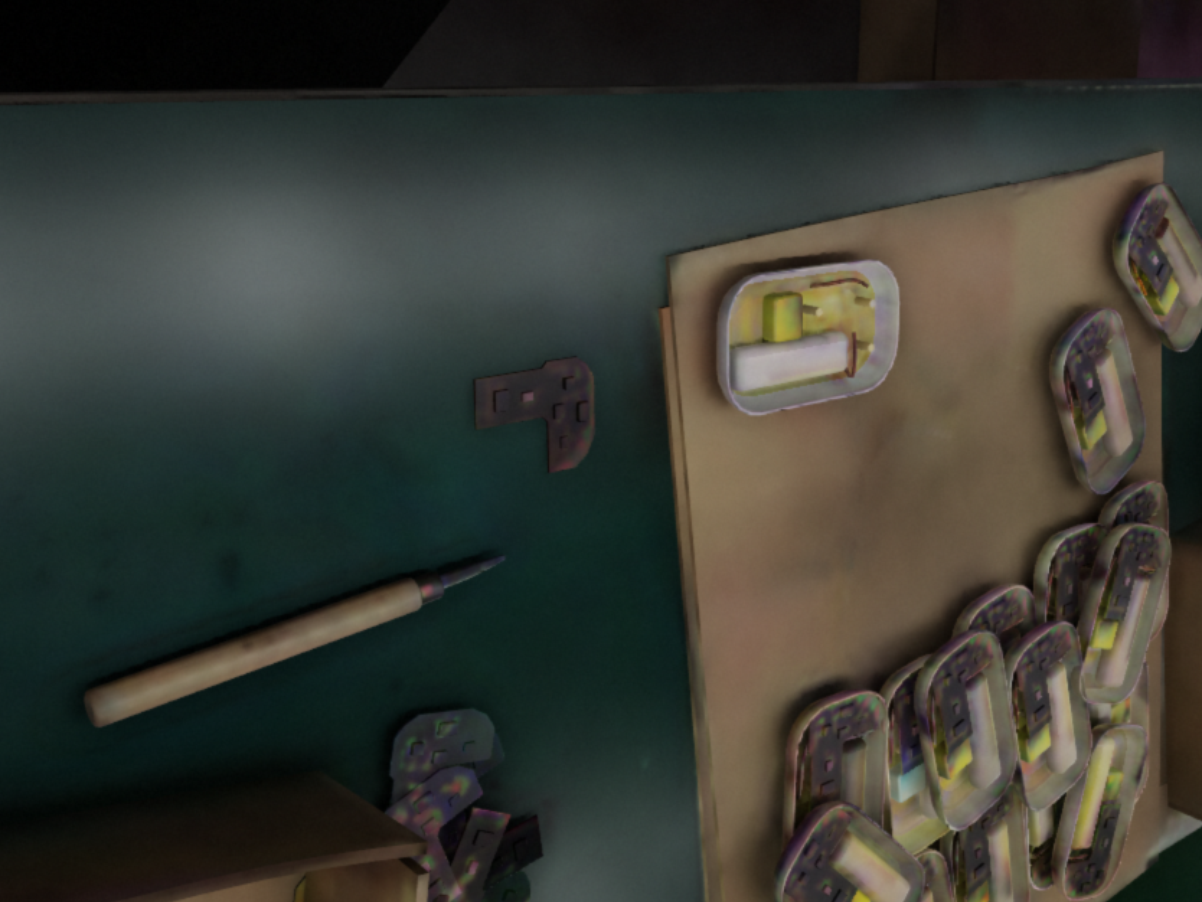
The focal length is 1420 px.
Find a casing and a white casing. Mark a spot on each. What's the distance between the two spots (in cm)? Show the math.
Casing: pixel (1098, 437), depth ≈ 65.2 cm
White casing: pixel (802, 319), depth ≈ 51.6 cm
Offset across the image ≈ 15.4 cm
Depth offset = 65.2 − 51.6 = 13.6 cm
Distance = √(offset across the image² + depth offset²) = √(15.4² + 13.6²) = 20.5 cm
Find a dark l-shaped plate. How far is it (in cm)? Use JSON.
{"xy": [499, 396], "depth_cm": 45.1}
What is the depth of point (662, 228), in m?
0.486
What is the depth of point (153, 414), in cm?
38.4
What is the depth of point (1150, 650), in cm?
73.4
